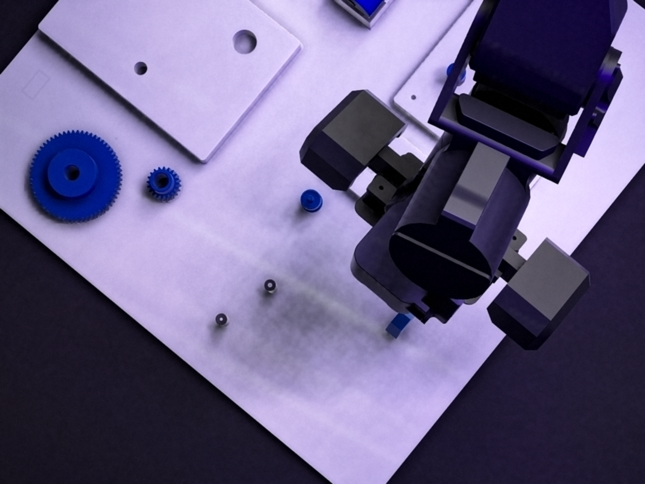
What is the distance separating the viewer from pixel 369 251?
0.94 metres

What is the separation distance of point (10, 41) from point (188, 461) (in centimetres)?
31.7

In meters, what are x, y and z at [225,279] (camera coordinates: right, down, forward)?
(-0.066, 0.025, 1.123)

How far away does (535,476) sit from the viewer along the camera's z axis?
3.620 feet

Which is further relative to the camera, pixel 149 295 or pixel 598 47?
pixel 149 295

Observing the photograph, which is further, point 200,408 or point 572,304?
point 200,408

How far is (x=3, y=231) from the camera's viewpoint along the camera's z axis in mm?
1141

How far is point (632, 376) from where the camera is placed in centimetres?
110.7

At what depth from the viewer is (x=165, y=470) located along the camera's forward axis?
1.12 metres

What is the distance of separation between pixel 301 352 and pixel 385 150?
182 mm

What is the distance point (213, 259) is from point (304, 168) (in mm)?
88

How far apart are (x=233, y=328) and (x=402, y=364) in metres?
0.12

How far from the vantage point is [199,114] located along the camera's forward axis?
3.681ft

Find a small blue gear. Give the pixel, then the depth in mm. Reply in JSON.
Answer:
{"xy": [171, 191], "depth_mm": 1120}

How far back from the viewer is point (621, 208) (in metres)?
1.12

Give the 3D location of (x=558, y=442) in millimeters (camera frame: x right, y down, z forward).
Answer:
(158, 134, 1105)

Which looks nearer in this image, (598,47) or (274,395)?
(598,47)

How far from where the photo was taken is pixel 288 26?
1.14m
